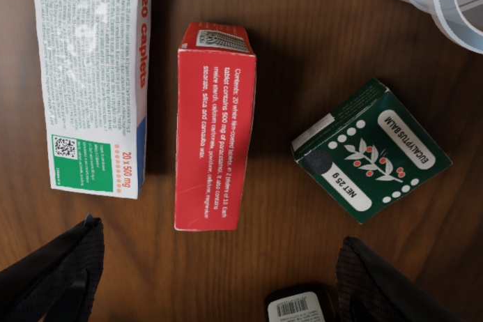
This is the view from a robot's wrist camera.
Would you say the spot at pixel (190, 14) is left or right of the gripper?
left
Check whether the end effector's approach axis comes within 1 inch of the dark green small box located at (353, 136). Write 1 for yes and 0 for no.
0
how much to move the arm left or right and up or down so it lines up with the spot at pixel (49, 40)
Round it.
3 inches to the left / 2 inches up
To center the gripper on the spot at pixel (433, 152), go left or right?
right
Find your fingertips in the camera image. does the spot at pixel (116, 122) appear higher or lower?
higher
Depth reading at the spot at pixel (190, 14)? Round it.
7 inches
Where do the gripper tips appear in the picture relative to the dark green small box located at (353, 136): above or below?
below
